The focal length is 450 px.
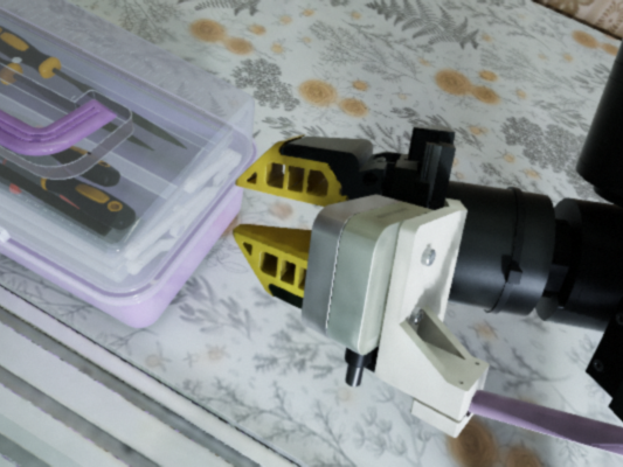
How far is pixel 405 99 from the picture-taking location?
50.8 centimetres

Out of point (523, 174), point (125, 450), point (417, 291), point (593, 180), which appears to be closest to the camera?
point (417, 291)

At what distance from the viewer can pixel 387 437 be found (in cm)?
31.5

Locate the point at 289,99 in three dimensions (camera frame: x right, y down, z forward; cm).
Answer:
(-2.3, -14.0, 47.5)

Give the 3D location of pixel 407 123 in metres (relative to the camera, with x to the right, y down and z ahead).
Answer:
(0.103, -0.119, 0.488)

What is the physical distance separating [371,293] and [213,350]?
226 mm

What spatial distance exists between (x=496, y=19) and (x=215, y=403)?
619 mm

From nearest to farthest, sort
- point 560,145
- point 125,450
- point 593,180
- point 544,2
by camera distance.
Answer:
point 593,180 < point 125,450 < point 560,145 < point 544,2

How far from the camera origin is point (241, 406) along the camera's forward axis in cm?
30.9

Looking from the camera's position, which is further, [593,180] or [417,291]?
[593,180]

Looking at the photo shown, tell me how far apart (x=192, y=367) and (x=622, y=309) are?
0.258 meters

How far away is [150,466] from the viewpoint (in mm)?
290

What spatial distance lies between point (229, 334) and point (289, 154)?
179 mm

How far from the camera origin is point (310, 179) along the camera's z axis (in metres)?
0.202

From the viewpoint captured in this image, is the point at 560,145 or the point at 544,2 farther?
the point at 544,2

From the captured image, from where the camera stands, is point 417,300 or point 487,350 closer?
point 417,300

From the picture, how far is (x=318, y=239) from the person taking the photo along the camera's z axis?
0.133 metres

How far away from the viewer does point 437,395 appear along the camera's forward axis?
0.428ft

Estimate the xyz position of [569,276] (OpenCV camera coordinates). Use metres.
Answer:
(0.106, 0.017, 0.186)

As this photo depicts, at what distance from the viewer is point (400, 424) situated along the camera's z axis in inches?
12.65

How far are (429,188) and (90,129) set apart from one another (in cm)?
19.2

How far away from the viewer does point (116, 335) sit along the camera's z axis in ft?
1.046

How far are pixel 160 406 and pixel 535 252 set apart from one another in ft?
0.839
